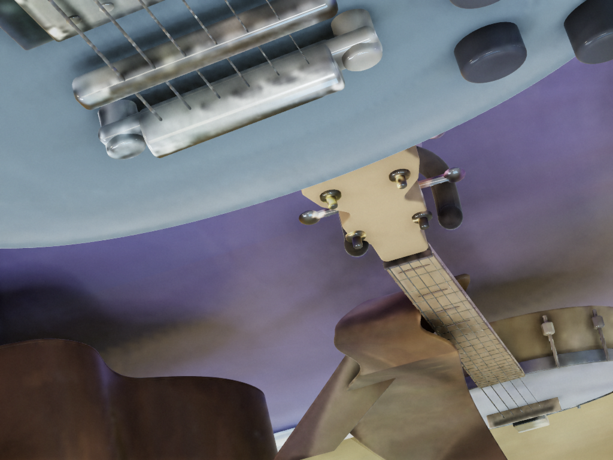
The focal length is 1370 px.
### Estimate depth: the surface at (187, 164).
That's 19.9 inches.

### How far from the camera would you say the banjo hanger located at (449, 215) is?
That's 33.6 inches.

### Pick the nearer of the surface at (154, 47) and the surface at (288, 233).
It's the surface at (154, 47).

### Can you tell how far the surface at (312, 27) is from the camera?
It's 17.3 inches away.

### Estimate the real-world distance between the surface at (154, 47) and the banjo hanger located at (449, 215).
Looks like 18.3 inches.

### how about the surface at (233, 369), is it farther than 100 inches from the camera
No.

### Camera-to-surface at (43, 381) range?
Estimated at 40.7 inches.

